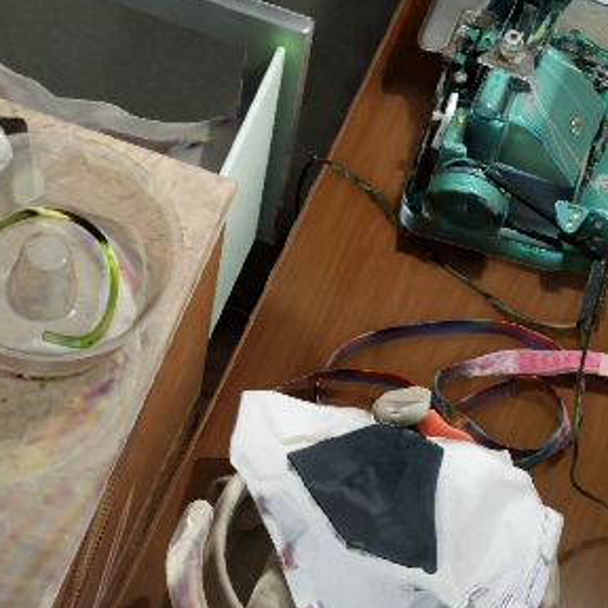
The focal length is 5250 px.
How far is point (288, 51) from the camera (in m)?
4.489
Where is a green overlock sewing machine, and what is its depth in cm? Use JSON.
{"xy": [484, 140], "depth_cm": 442.7}
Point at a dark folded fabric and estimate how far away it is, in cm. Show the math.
Pixel: (383, 499)
Endpoints: (308, 491), (434, 500)
Size in the image = √((434 − 308)² + (500 − 491)²) = 126 px
Physical size ≈ 10.2 cm
Distance = focal length × physical size / size in the image = 5250 × 10.2 / 126 = 425.0 cm
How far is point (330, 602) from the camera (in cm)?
421.7
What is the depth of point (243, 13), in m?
4.471
